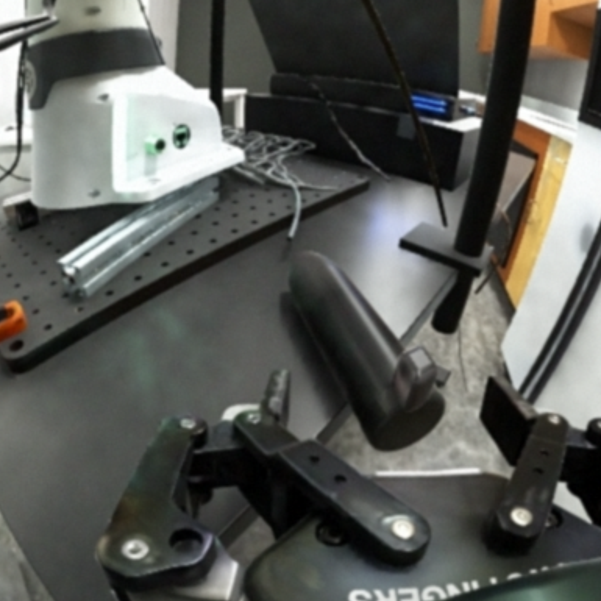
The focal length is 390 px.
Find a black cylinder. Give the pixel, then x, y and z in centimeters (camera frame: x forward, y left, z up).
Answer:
(361, 353), at (18.1, -2.9, -2.5)

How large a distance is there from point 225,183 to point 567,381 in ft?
3.070

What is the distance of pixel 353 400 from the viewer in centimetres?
17.5

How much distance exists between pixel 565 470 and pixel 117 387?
21.6 cm

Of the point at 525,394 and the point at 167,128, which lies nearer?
the point at 167,128

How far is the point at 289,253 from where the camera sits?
1.096 ft

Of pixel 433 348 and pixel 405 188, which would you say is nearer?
pixel 405 188

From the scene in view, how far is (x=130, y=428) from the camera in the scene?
0.584 ft

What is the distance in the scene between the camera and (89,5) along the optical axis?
200mm

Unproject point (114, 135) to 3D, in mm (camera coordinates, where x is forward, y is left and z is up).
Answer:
(256, 142, 126)

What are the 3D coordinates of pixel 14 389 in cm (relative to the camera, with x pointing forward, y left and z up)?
(18.7, 17.4, -5.3)

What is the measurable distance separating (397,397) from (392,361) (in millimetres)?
21

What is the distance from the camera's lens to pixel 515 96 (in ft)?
0.800

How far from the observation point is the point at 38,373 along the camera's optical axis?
0.200 meters

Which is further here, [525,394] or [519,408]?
[525,394]

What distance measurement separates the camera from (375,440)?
0.161 m

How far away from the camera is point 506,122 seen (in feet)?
0.844

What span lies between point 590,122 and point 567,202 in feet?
0.821
